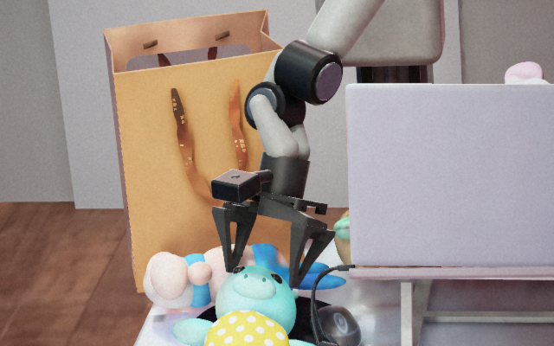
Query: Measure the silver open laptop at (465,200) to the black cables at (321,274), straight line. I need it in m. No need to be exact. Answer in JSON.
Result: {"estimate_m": 0.2}
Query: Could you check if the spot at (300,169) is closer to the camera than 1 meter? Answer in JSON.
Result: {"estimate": false}
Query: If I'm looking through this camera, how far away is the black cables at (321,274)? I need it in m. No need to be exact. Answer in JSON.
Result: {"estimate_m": 2.4}
